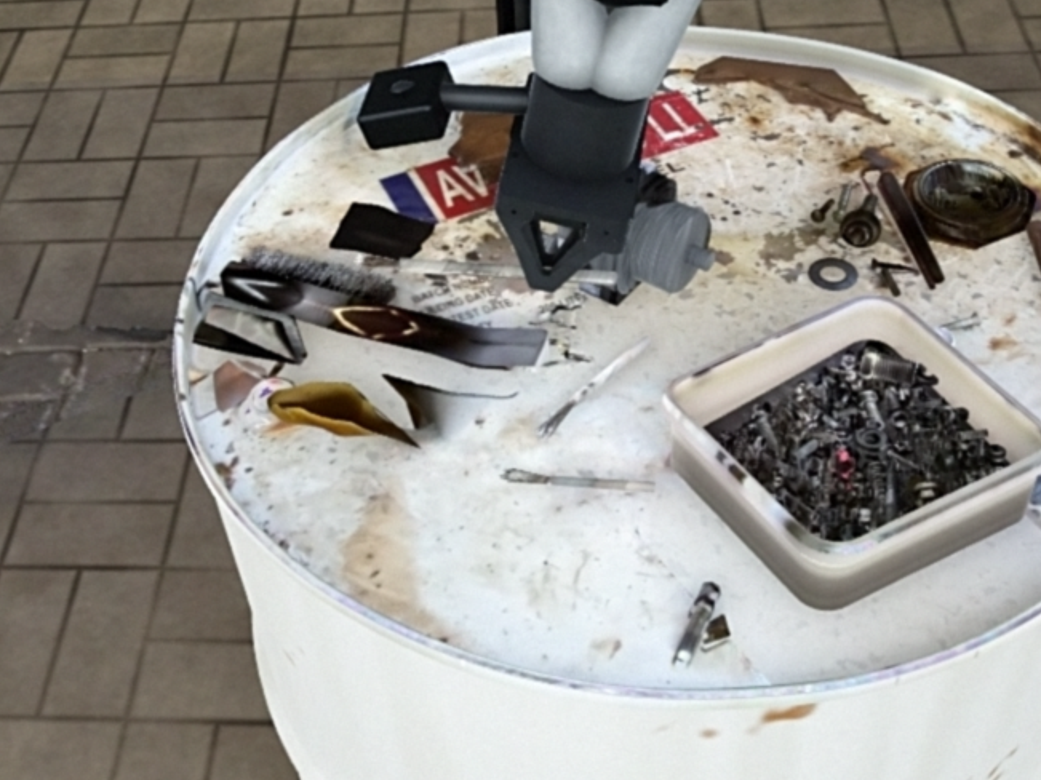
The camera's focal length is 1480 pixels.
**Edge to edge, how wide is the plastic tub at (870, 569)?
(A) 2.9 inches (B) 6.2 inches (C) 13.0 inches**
(B)

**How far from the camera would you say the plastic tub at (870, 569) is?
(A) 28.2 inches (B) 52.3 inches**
(A)

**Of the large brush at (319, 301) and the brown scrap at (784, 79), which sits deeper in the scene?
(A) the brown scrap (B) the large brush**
(A)

